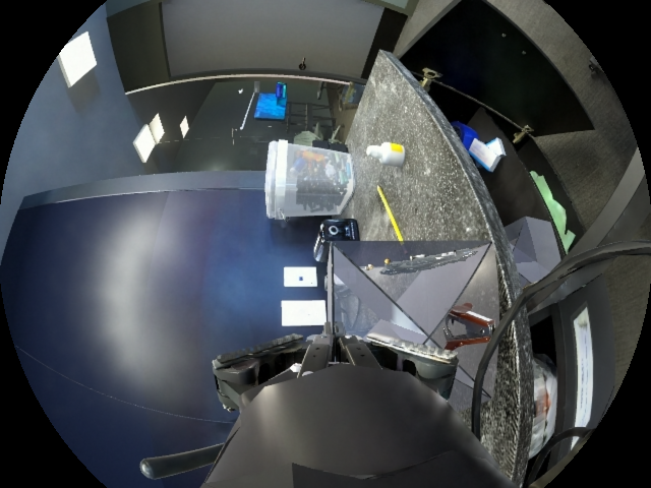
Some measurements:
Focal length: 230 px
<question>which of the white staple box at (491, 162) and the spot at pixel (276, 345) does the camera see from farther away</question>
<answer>The white staple box at (491, 162)</answer>
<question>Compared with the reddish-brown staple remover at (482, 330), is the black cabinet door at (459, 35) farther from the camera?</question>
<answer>Yes</answer>
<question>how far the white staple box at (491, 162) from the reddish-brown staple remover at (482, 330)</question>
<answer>55.7 cm</answer>
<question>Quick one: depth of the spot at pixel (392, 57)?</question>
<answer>39.9 cm</answer>
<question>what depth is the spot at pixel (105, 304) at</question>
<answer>55.8 cm</answer>
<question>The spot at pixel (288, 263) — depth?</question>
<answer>79.6 cm</answer>
